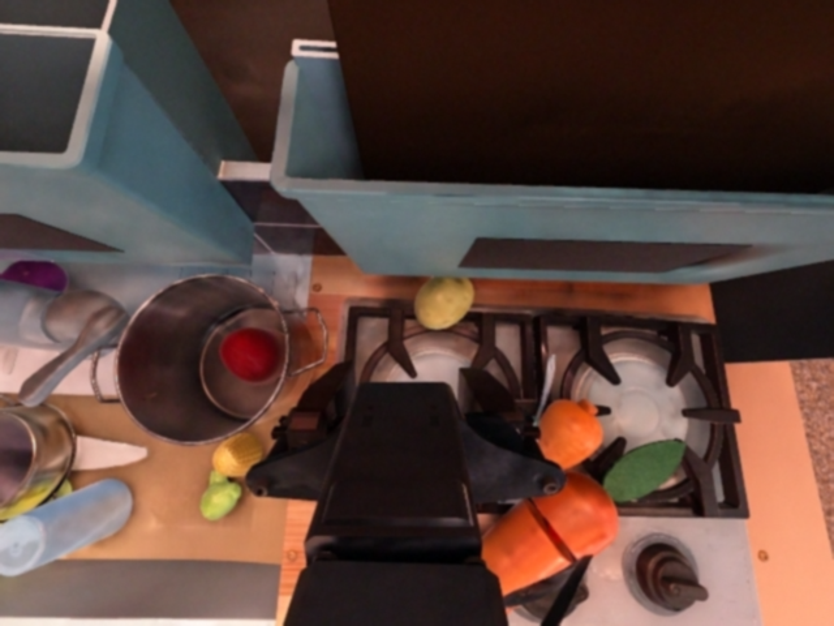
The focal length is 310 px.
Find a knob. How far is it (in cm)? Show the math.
Location: (671, 594)
Opposite edges: (643, 593), (691, 564)
Apparent size = √((691 - 643)² + (593 - 564)²) = 56 px
Real size ≈ 3.4 cm
Distance = focal length · real size / apparent size = 310 · 3.4 / 56 = 18.8 cm
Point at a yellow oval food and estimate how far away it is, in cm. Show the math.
Location: (448, 305)
Opposite edges: (414, 303), (471, 303)
Apparent size = 471 - 414 = 57 px
Real size ≈ 3.7 cm
Distance = focal length · real size / apparent size = 310 · 3.7 / 57 = 20.1 cm
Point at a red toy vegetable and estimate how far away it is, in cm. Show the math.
Location: (258, 357)
Opposite edges: (252, 327), (252, 384)
Apparent size = 384 - 327 = 57 px
Real size ≈ 3.7 cm
Distance = focal length · real size / apparent size = 310 · 3.7 / 57 = 20.1 cm
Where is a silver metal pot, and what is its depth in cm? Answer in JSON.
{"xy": [184, 369], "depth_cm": 21.6}
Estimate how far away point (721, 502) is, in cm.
21.4
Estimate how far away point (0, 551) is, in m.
0.22
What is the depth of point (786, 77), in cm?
9.1
